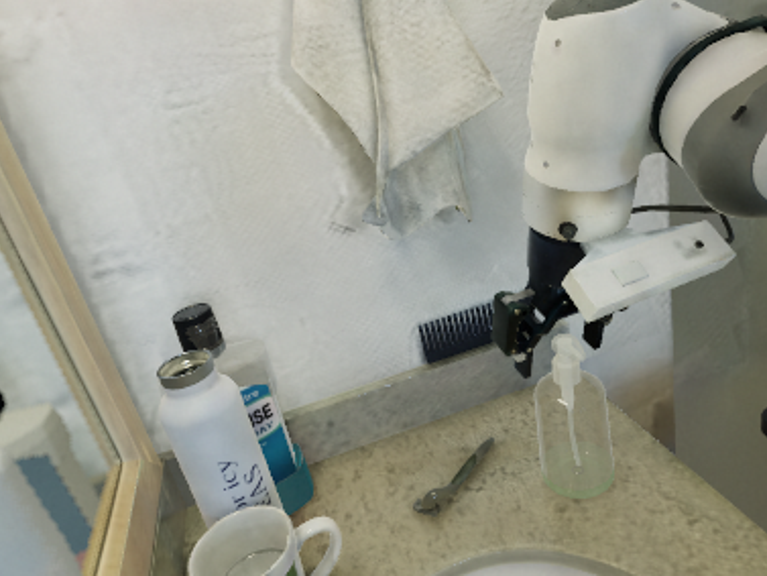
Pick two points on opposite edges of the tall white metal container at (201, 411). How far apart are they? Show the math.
Physical size ≈ 15.8 cm
Edges: (180, 354), (239, 510)
Size in the image = sqrt((239 - 180)^2 + (510 - 354)^2) = 167 px
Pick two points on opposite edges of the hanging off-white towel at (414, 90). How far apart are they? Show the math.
Physical size ≈ 14.5 cm
Edges: (346, 123), (483, 59)
Size in the image = sqrt((483 - 346)^2 + (123 - 59)^2) = 151 px
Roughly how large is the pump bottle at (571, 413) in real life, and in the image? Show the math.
Physical size ≈ 17.9 cm
Edges: (562, 333), (581, 498)
Size in the image = sqrt((581 - 562)^2 + (498 - 333)^2) = 166 px
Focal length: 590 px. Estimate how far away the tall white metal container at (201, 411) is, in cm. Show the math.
Distance = focal length * physical size / size in the image = 590 * 15.8 / 167 = 55.8 cm
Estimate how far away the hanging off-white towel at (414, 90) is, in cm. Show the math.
Distance = focal length * physical size / size in the image = 590 * 14.5 / 151 = 56.7 cm
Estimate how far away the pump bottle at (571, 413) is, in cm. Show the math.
Distance = focal length * physical size / size in the image = 590 * 17.9 / 166 = 63.6 cm
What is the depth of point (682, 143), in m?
0.386
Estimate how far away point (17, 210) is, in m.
0.501
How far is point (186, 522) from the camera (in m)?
0.710
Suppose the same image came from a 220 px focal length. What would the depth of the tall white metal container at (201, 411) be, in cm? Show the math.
Distance = focal length * physical size / size in the image = 220 * 15.8 / 167 = 20.8 cm
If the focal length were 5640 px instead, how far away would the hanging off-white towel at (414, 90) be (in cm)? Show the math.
Distance = focal length * physical size / size in the image = 5640 * 14.5 / 151 = 541.6 cm
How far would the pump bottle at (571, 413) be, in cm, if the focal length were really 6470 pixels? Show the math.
Distance = focal length * physical size / size in the image = 6470 * 17.9 / 166 = 697.7 cm
